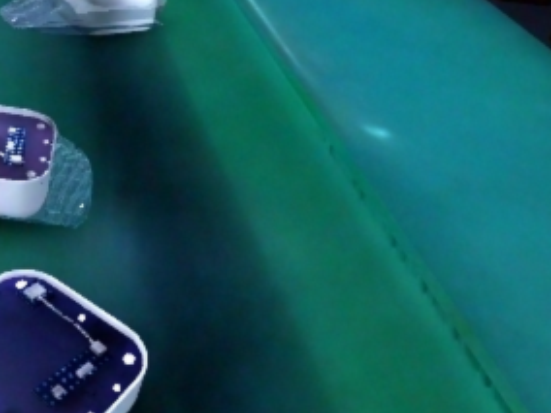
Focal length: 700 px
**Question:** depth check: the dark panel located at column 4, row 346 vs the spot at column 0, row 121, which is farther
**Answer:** spot at column 0, row 121

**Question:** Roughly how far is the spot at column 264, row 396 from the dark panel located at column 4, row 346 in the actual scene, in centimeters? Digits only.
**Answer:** 16

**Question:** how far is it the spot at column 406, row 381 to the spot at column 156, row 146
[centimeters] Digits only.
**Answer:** 27

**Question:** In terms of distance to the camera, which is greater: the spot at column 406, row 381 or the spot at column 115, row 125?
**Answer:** spot at column 115, row 125

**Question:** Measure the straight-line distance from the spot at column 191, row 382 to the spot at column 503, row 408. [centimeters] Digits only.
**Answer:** 20

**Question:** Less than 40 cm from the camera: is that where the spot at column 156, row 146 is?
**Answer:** No.

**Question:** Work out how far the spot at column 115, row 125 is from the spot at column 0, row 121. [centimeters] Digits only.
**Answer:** 12

